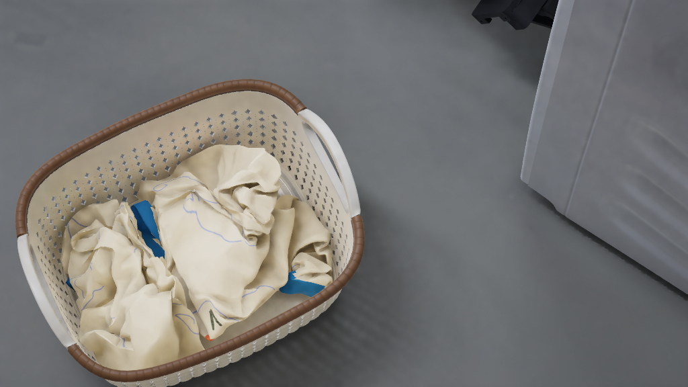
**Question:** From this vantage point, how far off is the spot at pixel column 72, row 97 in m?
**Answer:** Roughly 2.1 metres

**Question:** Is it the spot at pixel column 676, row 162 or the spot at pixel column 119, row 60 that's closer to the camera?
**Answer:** The spot at pixel column 676, row 162

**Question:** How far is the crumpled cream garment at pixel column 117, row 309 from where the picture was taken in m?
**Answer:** Roughly 1.9 metres

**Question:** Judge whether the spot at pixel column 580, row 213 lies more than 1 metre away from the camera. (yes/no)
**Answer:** Yes

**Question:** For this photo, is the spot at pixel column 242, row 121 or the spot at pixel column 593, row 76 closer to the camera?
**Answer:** The spot at pixel column 593, row 76

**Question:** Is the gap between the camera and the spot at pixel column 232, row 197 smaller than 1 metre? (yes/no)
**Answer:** No

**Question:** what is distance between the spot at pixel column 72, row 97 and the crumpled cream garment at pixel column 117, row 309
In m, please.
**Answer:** Roughly 0.3 metres

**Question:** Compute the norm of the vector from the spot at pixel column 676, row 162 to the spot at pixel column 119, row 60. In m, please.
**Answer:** Roughly 0.6 metres

